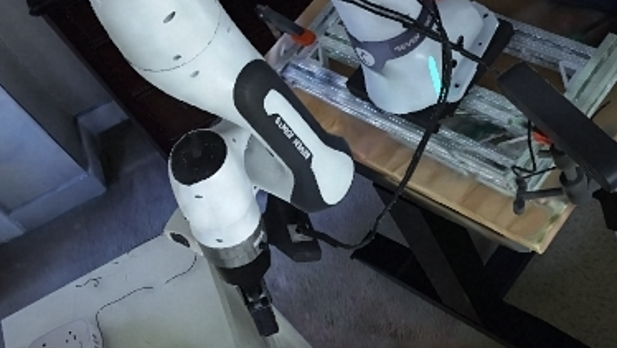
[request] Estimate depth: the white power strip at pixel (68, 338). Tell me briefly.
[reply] The white power strip at pixel (68, 338) sits about 146 cm away.
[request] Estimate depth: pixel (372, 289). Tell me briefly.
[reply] Pixel (372, 289) sits about 216 cm away.
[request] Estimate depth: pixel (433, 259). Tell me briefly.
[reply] Pixel (433, 259) sits about 171 cm away.
